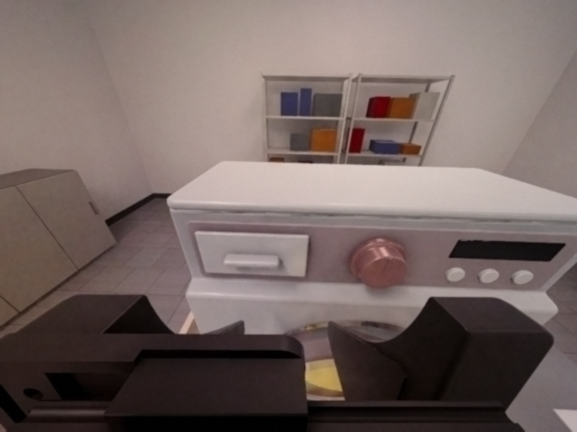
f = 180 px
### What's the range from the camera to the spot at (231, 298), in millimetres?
187 mm

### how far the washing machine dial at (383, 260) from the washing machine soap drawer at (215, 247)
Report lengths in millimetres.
146 mm

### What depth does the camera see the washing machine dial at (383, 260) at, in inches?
5.9 in

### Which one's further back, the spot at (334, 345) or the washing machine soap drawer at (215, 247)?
the washing machine soap drawer at (215, 247)

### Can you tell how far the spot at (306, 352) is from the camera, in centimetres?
19.8 cm

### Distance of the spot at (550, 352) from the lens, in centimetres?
60.8 cm

